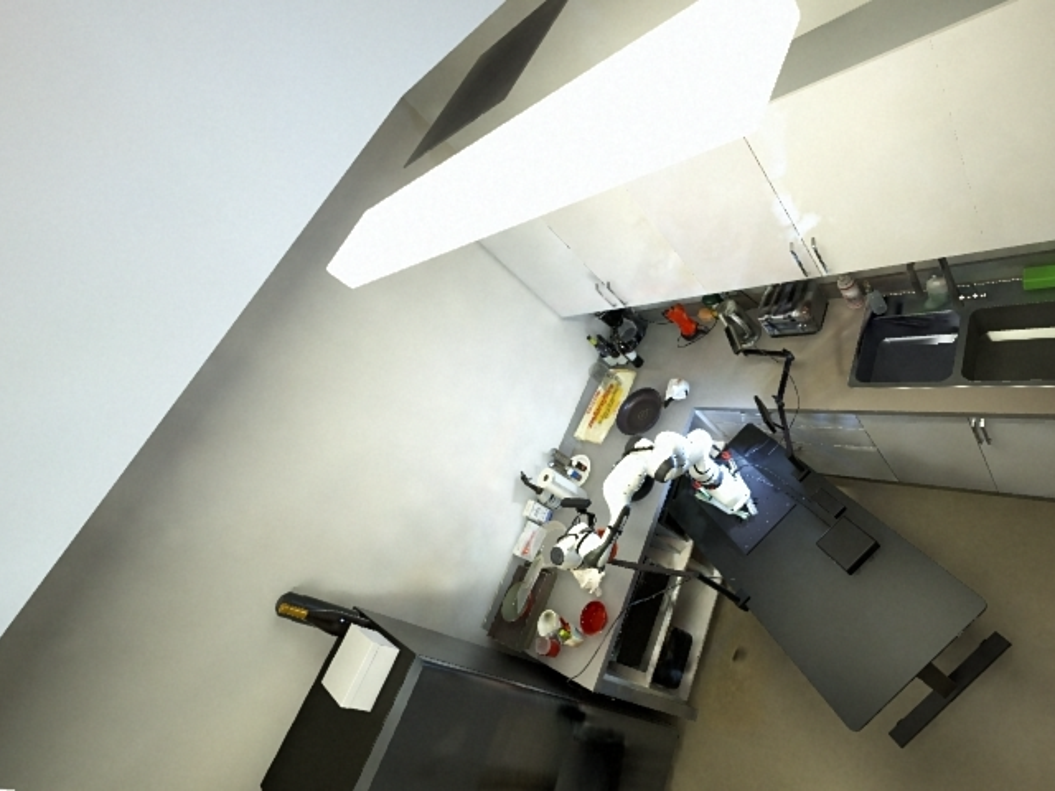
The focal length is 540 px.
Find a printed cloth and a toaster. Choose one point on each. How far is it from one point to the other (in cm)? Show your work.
Printed cloth: pixel (602, 419), depth ≈ 334.0 cm
Toaster: pixel (797, 318), depth ≈ 259.6 cm
Gap across the image ≈ 106.1 cm
Depth gap = 334.0 - 259.6 = 74.4 cm
Straight-line distance = √(gap across the image² + depth gap²) = √(106.1² + 74.4²) = 129.6 cm
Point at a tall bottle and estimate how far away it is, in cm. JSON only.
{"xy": [340, 622], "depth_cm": 219.1}
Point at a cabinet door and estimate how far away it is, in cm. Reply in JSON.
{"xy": [622, 257], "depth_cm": 255.5}
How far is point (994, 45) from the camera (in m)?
1.27
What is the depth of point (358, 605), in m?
2.48
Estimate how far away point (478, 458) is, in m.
2.92
